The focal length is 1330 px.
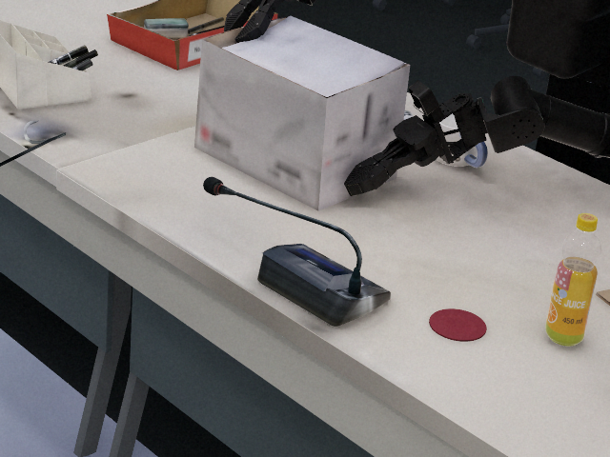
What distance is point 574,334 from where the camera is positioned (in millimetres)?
2048

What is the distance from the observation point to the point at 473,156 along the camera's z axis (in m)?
2.590

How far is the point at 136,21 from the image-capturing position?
10.078 ft

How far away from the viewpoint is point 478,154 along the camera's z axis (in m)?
2.554

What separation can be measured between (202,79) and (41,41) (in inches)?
18.52

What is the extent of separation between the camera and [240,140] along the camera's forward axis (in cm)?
247.4

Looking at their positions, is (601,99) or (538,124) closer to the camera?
(538,124)

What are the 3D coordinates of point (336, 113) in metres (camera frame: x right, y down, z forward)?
(0.055, -0.199, 2.313)

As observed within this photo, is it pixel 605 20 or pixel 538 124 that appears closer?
pixel 538 124

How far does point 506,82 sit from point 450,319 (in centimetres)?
53.7

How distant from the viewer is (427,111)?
2.351 meters

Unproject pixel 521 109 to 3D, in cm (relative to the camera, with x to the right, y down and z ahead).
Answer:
(38.2, -21.1, 234.9)

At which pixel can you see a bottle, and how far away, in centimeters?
[573, 269], 200.7 centimeters

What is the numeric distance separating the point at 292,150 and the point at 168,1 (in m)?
0.896

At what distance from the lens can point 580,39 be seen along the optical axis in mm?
2650

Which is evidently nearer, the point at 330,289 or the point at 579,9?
the point at 330,289

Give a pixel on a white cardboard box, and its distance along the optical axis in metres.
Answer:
(347, 129), 2.355 metres

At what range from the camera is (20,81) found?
2627mm

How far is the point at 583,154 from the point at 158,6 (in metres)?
1.034

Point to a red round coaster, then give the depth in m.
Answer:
[450,325], 2.085 m
